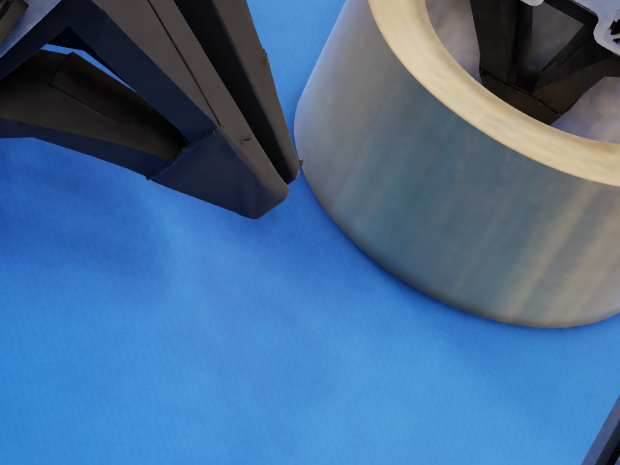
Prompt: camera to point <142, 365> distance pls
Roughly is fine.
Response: It's 49 cm away.

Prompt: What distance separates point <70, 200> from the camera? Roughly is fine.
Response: Maybe 52 cm.

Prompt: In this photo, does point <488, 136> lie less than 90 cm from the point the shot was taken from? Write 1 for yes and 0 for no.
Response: 1

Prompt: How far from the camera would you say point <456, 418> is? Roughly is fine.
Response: Close to 51 cm.

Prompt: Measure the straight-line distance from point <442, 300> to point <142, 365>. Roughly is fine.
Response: It comes to 9 cm.

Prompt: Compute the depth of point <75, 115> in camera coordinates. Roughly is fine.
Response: Estimated at 47 cm.

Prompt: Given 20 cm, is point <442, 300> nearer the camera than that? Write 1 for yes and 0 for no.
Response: 0

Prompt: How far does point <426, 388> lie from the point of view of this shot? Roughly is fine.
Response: Roughly 51 cm from the viewpoint.

